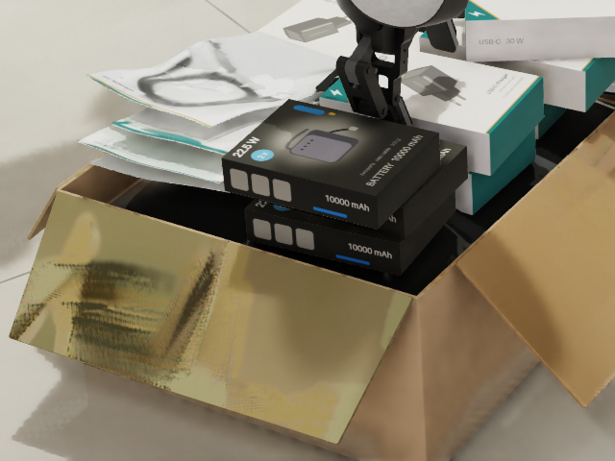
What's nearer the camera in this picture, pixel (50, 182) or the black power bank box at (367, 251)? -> The black power bank box at (367, 251).
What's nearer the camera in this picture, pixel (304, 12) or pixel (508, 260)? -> Pixel (508, 260).
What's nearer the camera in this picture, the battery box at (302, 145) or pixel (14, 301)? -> The battery box at (302, 145).
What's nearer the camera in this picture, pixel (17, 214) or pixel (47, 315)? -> Pixel (47, 315).
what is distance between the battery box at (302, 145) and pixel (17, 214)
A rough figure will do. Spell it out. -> Fifty-one centimetres.
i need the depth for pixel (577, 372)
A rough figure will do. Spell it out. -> One hundred seventy centimetres.
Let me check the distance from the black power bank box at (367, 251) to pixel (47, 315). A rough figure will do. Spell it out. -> Twenty-seven centimetres.
